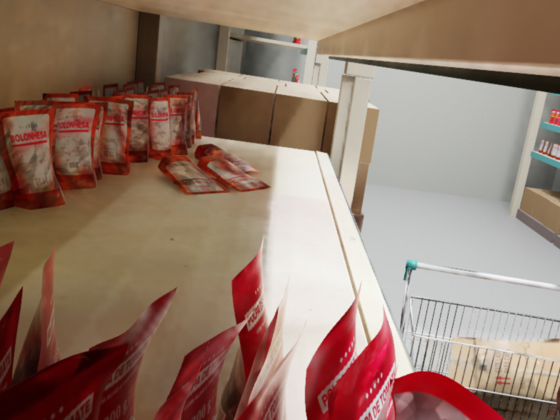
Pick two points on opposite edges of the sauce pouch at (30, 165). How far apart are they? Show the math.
Physical span ≈ 17.8 cm
Edge pixels: (24, 110), (36, 209)
Apparent span = √((36 − 24)² + (209 − 110)²) = 100 px
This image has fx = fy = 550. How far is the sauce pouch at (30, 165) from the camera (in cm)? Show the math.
Distance from the camera = focal length × physical span ÷ apparent span = 550 × 17.8 ÷ 100 = 97.9 cm
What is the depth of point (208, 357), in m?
0.354
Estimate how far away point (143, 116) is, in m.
1.472
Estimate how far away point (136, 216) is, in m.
1.046
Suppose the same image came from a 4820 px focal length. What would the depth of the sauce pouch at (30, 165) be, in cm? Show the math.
Distance from the camera = focal length × physical span ÷ apparent span = 4820 × 17.8 ÷ 100 = 858.0 cm
